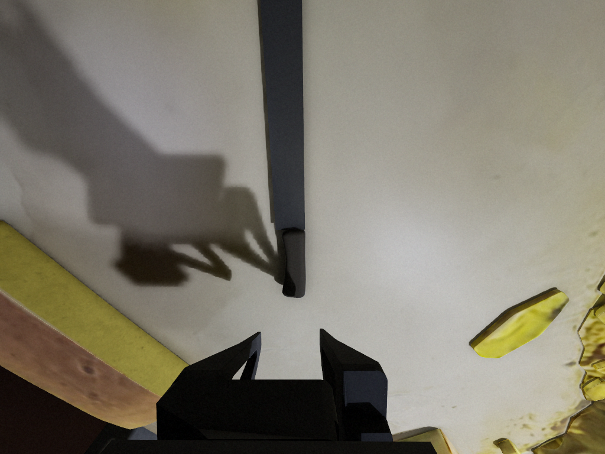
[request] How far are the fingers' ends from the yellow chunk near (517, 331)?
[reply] Around 26.1 cm.
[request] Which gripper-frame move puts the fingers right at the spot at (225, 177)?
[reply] 5.7 cm to the left, then 13.7 cm up, then 1.4 cm forward.
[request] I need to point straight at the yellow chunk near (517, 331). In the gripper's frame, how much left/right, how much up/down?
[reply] 25.5 cm to the right, then 2.8 cm down.
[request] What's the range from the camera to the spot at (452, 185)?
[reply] Around 16.1 cm.
